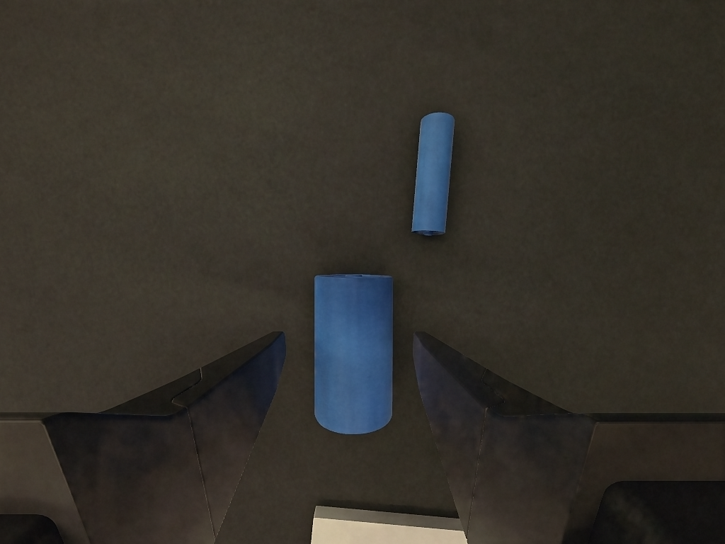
the thin blue rod at x=434, y=178 left-right offset from the gripper axis = 1.4 inches to the right.
distance, fingertips to the spot at pixel x=272, y=152 = 3.7 inches.
TCP to the thin blue rod at x=434, y=178 along tool axis = 1.0 inches.
the spot at pixel x=706, y=133 lateral offset from jaws = 6.6 inches to the right.
